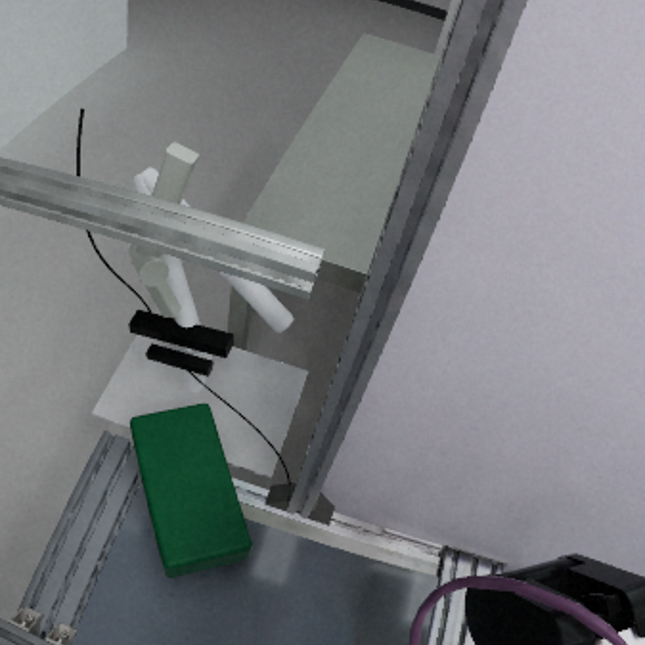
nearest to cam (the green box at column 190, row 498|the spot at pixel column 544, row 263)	The spot at pixel column 544, row 263.
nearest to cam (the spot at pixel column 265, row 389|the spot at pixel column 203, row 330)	The spot at pixel column 203, row 330.
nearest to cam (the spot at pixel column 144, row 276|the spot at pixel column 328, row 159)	The spot at pixel column 144, row 276.
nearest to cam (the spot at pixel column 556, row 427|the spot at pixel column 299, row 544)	The spot at pixel column 556, row 427.
